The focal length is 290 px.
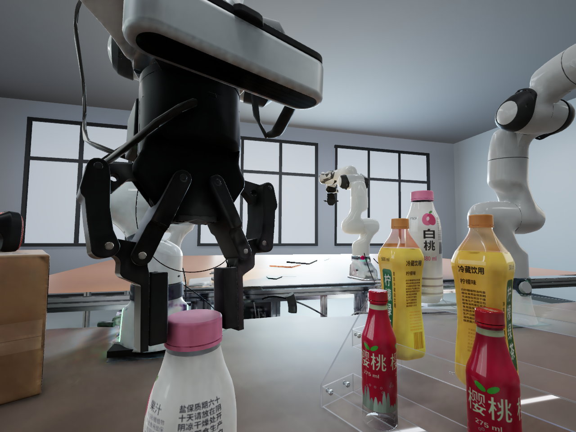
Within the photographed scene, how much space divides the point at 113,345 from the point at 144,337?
1.995ft

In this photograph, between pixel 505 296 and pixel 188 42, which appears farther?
pixel 505 296

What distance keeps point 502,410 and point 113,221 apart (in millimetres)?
742

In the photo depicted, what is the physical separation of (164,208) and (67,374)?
0.594m

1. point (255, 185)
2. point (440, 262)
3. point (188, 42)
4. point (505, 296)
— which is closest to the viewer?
point (188, 42)

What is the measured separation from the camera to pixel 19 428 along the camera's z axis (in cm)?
40.6

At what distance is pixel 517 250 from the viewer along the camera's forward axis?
0.917 meters

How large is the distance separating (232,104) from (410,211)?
41.9cm

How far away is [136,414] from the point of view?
0.439 metres

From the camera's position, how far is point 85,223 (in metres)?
0.175

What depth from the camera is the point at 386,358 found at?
401mm

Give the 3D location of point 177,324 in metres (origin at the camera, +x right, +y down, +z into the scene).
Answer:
(-0.071, 0.070, 0.189)

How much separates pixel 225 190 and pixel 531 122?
40.00 inches

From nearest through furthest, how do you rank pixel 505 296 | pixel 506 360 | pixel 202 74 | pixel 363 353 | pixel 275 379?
pixel 202 74 < pixel 506 360 < pixel 505 296 < pixel 363 353 < pixel 275 379

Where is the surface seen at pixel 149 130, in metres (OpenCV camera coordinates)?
(-0.086, -0.053, 0.181)

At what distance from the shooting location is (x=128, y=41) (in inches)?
5.44

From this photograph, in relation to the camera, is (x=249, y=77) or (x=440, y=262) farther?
(x=440, y=262)

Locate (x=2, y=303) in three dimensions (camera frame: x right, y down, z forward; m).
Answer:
(-0.455, 0.139, 0.464)

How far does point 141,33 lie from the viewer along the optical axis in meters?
0.131

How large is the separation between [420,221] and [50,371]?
2.509 feet

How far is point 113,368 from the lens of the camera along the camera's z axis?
0.589 meters

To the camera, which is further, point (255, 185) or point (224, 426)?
point (255, 185)

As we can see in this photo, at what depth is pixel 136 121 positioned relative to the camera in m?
0.220
